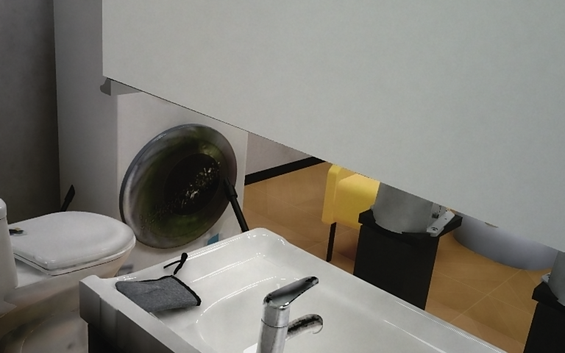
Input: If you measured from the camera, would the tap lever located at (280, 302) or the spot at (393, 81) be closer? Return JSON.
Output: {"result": "spot at (393, 81)"}
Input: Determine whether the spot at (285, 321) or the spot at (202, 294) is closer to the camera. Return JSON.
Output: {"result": "spot at (285, 321)"}
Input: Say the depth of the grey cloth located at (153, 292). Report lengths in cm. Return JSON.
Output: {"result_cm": 116.7}
